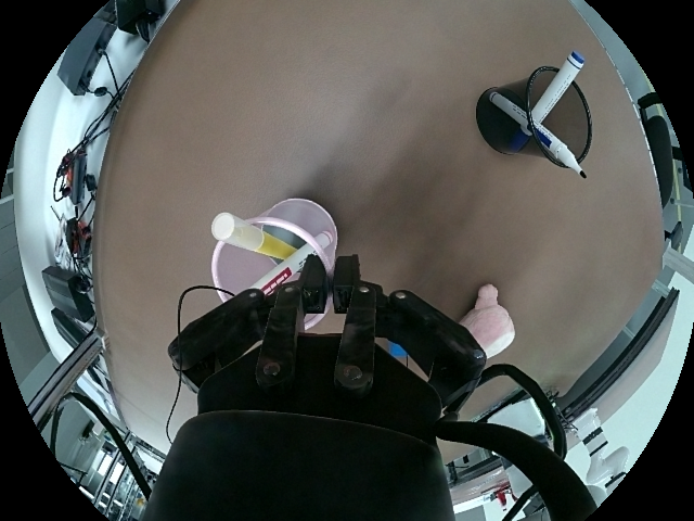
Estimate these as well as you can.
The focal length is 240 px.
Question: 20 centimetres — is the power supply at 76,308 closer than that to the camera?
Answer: No

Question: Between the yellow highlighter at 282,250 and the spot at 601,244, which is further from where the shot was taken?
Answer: spot at 601,244

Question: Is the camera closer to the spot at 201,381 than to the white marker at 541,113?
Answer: Yes

